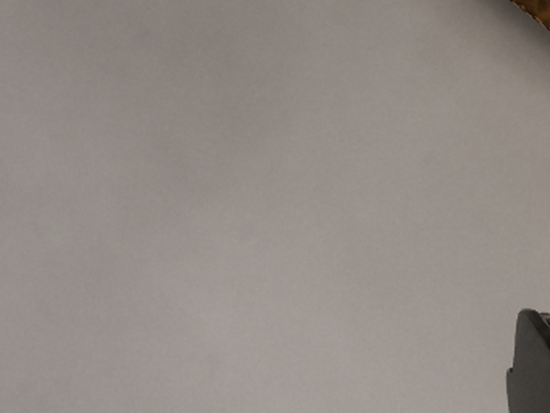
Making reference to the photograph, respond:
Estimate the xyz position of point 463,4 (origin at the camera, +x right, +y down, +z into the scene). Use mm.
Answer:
(35, -37, 210)

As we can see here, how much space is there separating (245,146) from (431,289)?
1.84 inches

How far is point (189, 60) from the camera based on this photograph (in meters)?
0.219

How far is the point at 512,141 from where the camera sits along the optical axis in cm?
21.6

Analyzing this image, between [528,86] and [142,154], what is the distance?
0.076 m

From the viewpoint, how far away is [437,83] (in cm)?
21.5

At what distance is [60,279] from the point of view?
236 mm

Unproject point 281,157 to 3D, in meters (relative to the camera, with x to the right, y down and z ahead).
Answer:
(0.001, -0.010, 0.223)

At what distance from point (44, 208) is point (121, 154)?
2.1 centimetres

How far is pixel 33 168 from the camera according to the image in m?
0.229

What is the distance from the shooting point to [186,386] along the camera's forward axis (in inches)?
9.46

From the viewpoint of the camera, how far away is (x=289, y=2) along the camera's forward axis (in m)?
0.213

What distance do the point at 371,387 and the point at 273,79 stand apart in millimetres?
67

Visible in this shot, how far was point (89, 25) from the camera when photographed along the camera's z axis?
219 mm

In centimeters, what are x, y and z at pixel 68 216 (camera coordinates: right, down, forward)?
(-4.3, 0.2, 23.2)

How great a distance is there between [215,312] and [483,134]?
6.5cm

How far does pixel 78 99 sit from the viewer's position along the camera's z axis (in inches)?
8.81

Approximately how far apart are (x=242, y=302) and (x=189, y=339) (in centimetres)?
1.4
